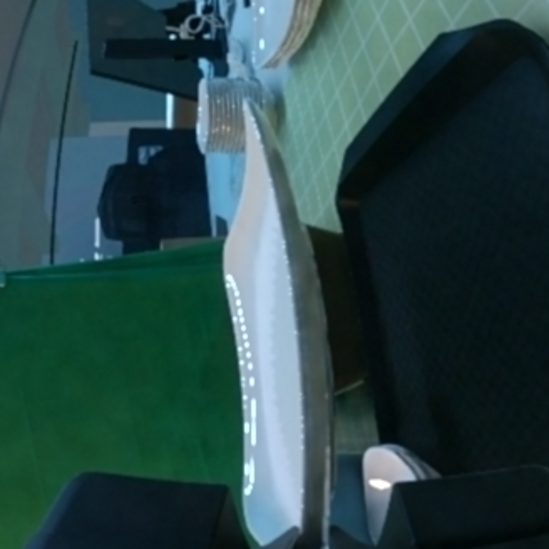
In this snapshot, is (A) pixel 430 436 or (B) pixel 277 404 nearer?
(B) pixel 277 404

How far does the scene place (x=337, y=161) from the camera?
20.41 inches

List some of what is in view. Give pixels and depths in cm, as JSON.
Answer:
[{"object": "white plate", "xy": [307, 446], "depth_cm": 13.4}]

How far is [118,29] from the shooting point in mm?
1292

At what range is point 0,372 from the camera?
634 mm

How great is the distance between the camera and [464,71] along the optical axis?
25.7cm

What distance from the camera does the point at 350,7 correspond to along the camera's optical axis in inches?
17.42

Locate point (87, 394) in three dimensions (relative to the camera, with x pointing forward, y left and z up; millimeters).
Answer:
(661, 290, -187)

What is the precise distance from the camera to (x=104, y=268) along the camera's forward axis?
75.5 centimetres

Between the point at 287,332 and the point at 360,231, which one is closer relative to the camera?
the point at 287,332

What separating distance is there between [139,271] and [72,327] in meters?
0.15

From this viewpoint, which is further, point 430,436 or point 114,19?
point 114,19

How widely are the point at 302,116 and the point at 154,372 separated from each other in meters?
0.45

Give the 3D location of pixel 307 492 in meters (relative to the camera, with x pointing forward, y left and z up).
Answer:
(0.130, -0.009, -0.067)

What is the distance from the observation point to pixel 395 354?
415 mm

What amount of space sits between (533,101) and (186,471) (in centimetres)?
65.8

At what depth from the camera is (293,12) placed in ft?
1.58

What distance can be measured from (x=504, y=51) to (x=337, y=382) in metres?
0.34
